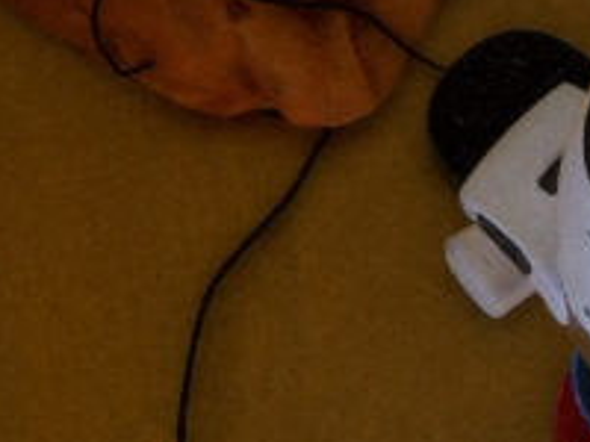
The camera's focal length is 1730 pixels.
camera distance: the point at (x=122, y=366) less than the point at (x=567, y=228)? Yes or no?
=> no
Compute the depth of the point at (x=134, y=263) in camera coordinates. Answer in centimeters.
=> 96.8 centimetres
Find the distance between the point at (x=110, y=187) and the camera. Answer in centimeters.
=> 98.5 centimetres
Let me know the depth of the point at (x=261, y=119). Answer in centimeters.
=> 98.4 centimetres
Can you tell how far the point at (x=92, y=402) is from the camera? Answer in centimeters.
=> 94.6 centimetres
Give an estimate of the distance between the point at (x=567, y=228) and the point at (x=122, y=366). Answer in centimeters.
=> 44.3 centimetres
